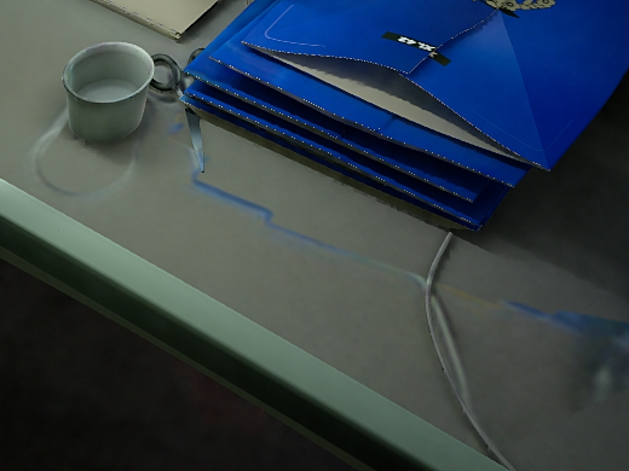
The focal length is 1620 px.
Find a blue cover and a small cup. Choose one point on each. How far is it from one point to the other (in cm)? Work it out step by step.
Blue cover: pixel (485, 57), depth: about 134.6 cm
Small cup: pixel (105, 99), depth: about 142.1 cm
Offset in the image plane: about 32.2 cm
Depth offset = 142.1 - 134.6 = 7.5 cm
Straight-line distance = sqrt(offset in the image plane^2 + depth offset^2) = sqrt(32.2^2 + 7.5^2) = 33.1 cm
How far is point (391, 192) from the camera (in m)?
1.332
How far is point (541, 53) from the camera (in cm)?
136.1
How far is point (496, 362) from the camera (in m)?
1.214
